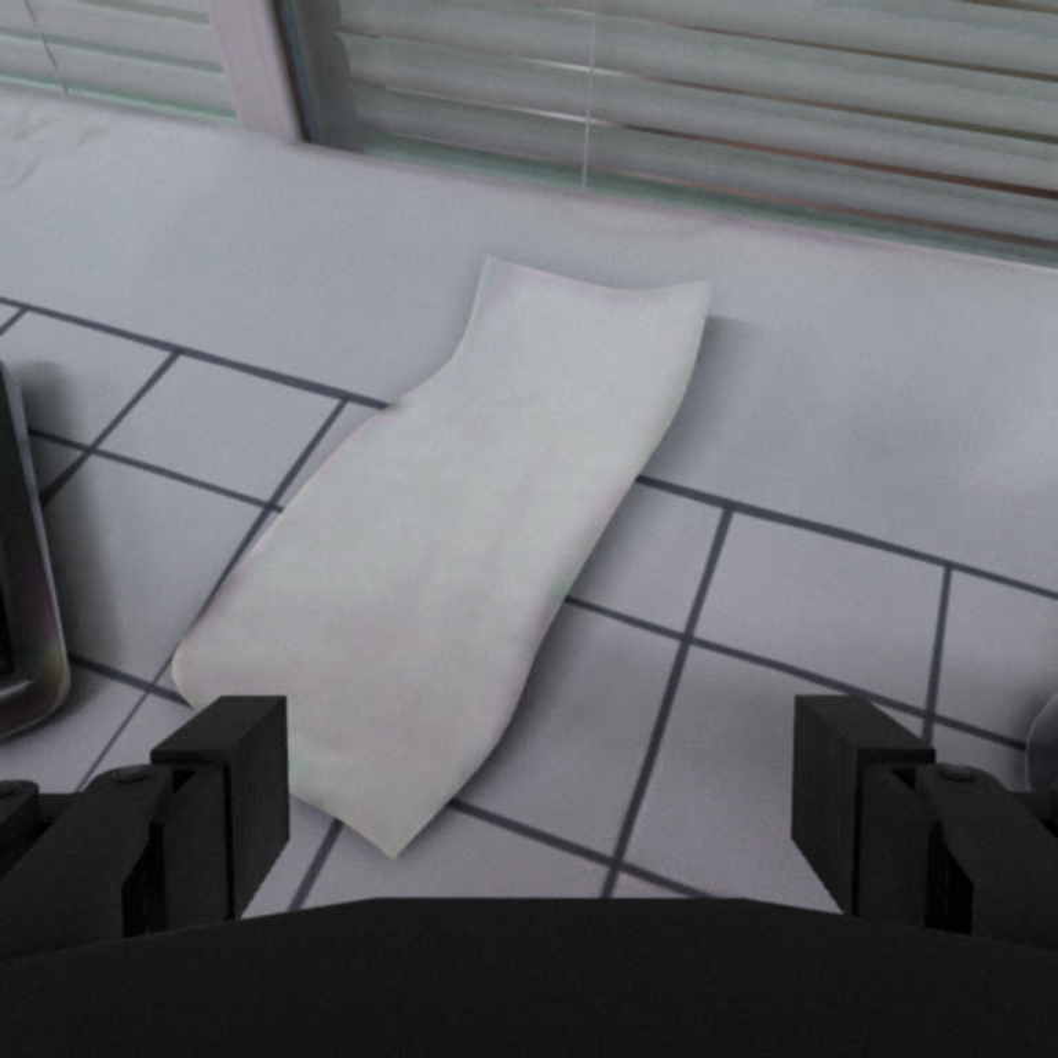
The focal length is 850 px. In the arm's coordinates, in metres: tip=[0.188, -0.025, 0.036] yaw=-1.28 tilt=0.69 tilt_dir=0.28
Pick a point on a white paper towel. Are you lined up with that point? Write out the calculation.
White paper towel: at (387, 681)
Going straight down, the gripper lands at: (532, 942)
Offset right in the picture ≈ -0.040 m
Offset up in the picture ≈ 0.065 m
Picture right, in the arm's axes = (cos(yaw), sin(yaw)) = (cos(-1.28), sin(-1.28)) = (0.287, -0.958)
Picture up, in the arm's axes = (-sin(yaw), cos(yaw)) = (0.958, 0.287)
Move = offset right * picture right + offset up * picture up = -0.040 * (0.287, -0.958) + 0.065 * (0.958, 0.287) = (0.051, 0.057) m
Goal = tip + move = (0.188, -0.025) + (0.051, 0.057) = (0.239, 0.032) m
Distance to move = sqrt(0.051^2 + 0.057^2) = 0.076 m
Lined up (within 0.02 m)? 0.076 >= 0.02, so no
